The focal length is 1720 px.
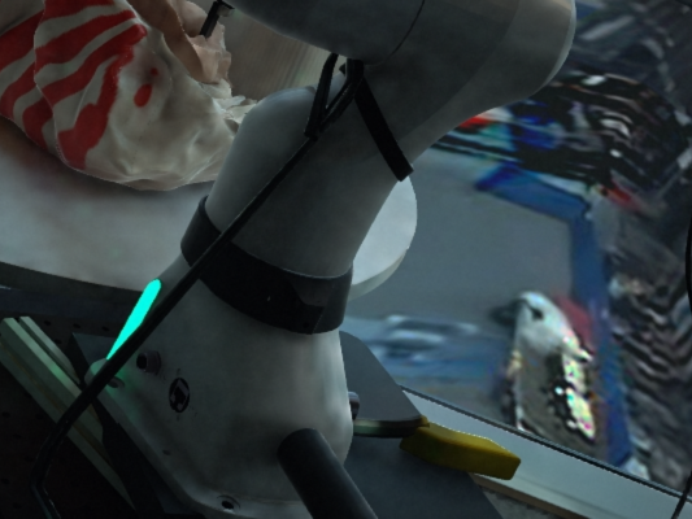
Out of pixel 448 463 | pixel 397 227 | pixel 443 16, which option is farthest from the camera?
pixel 397 227

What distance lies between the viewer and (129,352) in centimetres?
110.2

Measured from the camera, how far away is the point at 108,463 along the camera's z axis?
3.837 feet

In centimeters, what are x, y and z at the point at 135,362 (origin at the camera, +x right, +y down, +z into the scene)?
(-14.6, 7.2, 119.1)

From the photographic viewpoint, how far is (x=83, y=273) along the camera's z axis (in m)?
1.44

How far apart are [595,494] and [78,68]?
180.1cm

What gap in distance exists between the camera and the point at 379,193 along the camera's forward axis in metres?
1.14

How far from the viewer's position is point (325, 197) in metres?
1.12

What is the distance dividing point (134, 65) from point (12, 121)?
0.15 meters

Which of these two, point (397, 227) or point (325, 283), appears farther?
point (397, 227)

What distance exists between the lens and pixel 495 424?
126.62 inches

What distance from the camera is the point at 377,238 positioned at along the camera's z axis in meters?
1.78

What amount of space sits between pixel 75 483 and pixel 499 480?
1.94 meters

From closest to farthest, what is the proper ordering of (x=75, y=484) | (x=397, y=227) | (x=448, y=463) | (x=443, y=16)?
(x=443, y=16)
(x=75, y=484)
(x=448, y=463)
(x=397, y=227)

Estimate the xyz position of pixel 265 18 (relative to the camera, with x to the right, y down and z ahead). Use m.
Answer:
(-0.051, -0.151, 1.076)

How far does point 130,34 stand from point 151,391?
0.50 metres

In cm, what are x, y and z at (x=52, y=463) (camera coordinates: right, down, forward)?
(-19.9, 13.8, 115.8)

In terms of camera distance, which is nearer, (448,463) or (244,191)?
(244,191)

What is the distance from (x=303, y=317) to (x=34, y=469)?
0.659 feet

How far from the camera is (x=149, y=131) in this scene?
159.3 cm

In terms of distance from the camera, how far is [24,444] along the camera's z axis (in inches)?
45.83

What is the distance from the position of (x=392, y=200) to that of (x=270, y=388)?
0.80m

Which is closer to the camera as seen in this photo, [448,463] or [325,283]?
[325,283]
